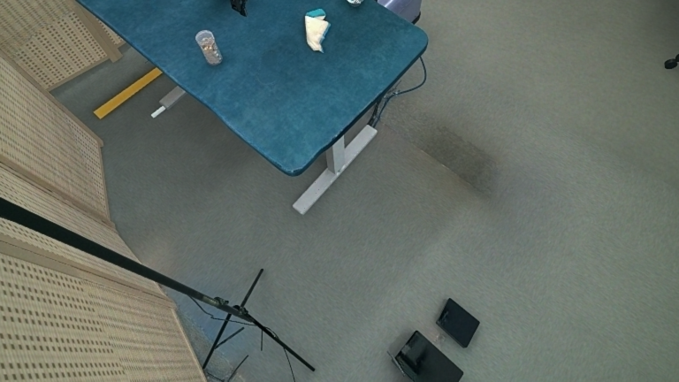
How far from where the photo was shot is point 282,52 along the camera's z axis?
1341 mm

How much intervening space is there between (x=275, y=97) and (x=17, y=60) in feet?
5.323

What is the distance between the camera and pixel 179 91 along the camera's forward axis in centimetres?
219.0

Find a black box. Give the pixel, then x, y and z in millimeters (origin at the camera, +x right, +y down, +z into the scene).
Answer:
(461, 331), at (503, 580, 1618)

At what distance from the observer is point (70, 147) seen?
1752 mm

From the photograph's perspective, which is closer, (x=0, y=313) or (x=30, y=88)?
(x=0, y=313)

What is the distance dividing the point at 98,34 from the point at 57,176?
101.4 cm

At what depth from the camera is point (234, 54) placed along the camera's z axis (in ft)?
4.408

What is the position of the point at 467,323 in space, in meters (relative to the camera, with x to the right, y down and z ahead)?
(0.532, 0.551, 1.630)

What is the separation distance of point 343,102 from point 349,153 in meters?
0.754

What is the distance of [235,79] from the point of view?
1.299 m

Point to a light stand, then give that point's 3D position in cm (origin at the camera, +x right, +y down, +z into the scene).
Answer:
[6,210], at (-37.3, 2.1, 43.8)

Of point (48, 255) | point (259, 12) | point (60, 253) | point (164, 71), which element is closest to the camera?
point (48, 255)

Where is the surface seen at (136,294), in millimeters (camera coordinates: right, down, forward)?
(-725, 371, 1398)

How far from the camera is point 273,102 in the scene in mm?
1256

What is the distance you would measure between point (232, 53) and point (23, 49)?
1.379 m

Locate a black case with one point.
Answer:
(432, 364)

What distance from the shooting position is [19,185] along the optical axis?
1.272m

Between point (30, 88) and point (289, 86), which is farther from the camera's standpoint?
point (30, 88)

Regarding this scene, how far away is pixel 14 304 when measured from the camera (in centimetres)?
80.6
